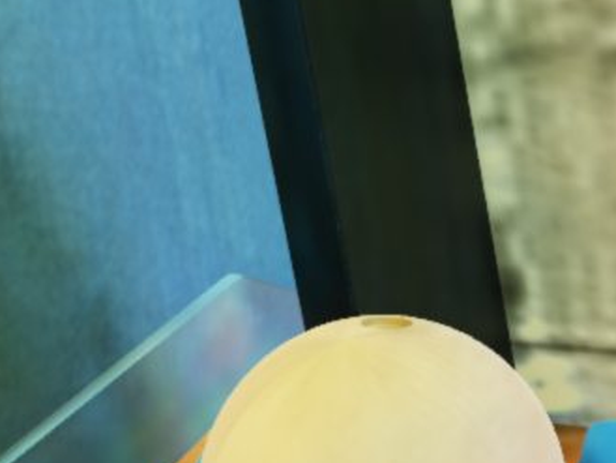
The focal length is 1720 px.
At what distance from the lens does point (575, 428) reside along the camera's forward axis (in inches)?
11.27

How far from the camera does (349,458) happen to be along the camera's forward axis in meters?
0.172

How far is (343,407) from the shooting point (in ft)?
0.574

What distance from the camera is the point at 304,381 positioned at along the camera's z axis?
17.9 cm

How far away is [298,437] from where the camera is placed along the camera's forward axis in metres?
0.175

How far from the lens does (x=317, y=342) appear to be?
0.184 meters

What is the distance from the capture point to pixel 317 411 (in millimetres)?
176

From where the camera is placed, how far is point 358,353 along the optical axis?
180 mm
